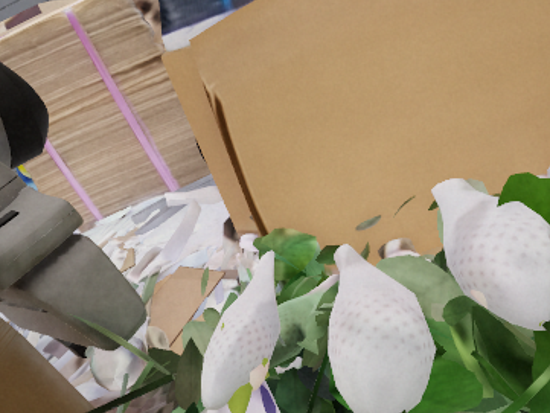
In this image, the depth of the point at (x=352, y=133) is roughly 32cm.
From the lens, the point at (x=342, y=113) is about 32cm away.
Seen from the camera, the point at (x=275, y=325) lies at a depth of 16cm.
